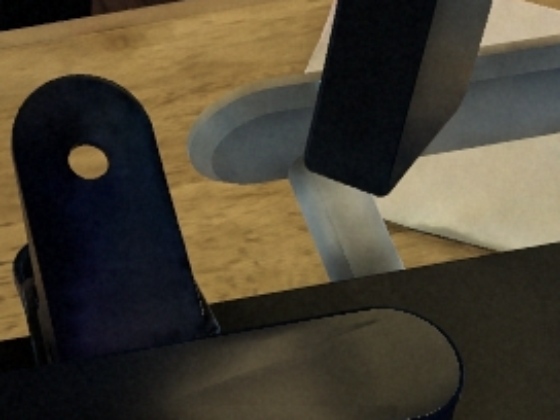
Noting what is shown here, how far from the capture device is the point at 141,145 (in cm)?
20.5

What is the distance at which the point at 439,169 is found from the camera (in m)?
0.552

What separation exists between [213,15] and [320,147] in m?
0.497

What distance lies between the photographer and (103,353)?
0.631 ft

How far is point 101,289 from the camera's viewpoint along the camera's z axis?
19.6 cm

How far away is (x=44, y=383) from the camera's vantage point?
18.7 cm

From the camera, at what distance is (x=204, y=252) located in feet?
1.682

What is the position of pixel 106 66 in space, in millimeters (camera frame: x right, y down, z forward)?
(-68, -56, 577)

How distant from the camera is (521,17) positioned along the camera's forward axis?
62.2cm

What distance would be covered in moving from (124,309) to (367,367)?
3.3 cm

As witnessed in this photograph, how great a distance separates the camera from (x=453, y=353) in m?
0.200

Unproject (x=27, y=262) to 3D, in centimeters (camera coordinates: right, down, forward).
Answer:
(-3.9, 0.8, 22.7)

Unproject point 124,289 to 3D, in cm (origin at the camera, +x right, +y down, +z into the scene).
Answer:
(-2.1, 1.1, 19.6)

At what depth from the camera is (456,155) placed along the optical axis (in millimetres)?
558
